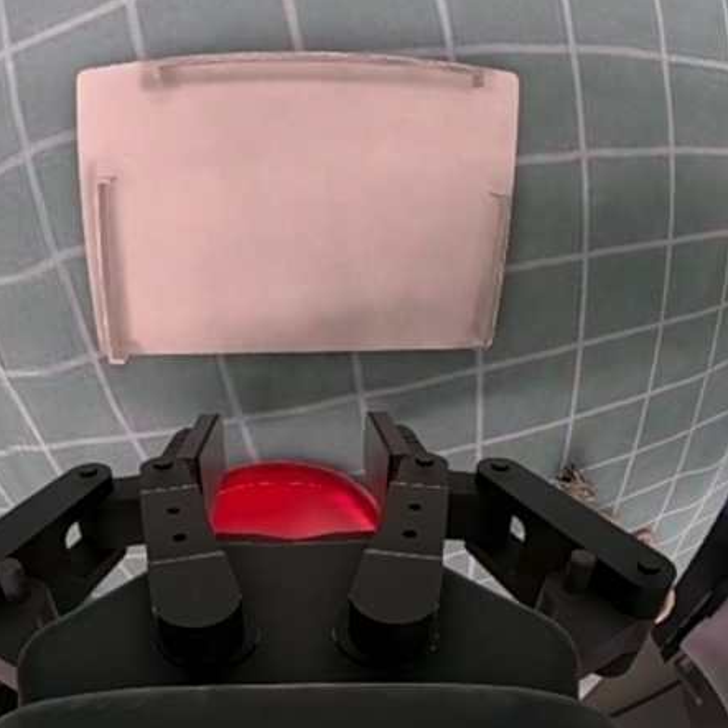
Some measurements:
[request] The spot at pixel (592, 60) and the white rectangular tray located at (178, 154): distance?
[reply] approx. 147 millimetres
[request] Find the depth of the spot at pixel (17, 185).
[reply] approx. 115 millimetres
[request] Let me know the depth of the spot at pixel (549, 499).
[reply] approx. 94 millimetres
